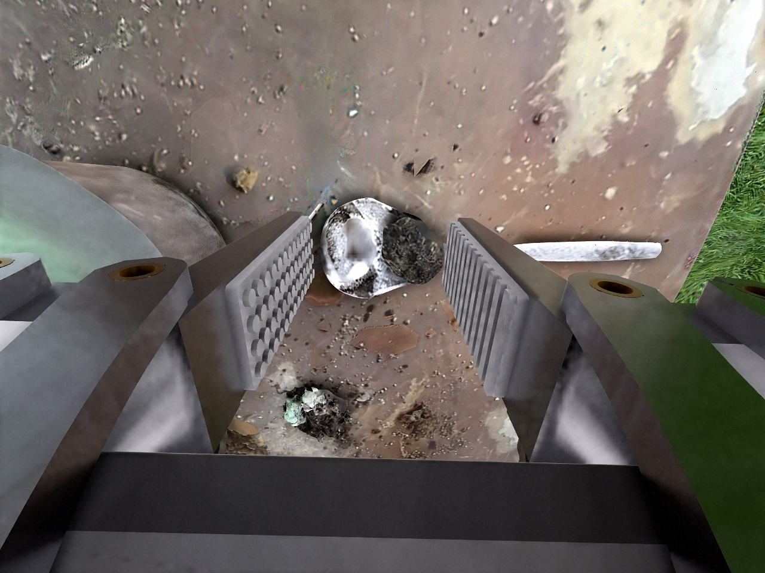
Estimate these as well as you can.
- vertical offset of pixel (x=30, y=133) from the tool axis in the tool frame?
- Up by 1.4 inches.
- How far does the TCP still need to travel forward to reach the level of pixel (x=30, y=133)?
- 3.4 inches.
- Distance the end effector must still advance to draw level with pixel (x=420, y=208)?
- 3.6 inches.
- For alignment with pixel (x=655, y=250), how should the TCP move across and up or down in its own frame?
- Right by 7.0 inches; down by 1.2 inches.
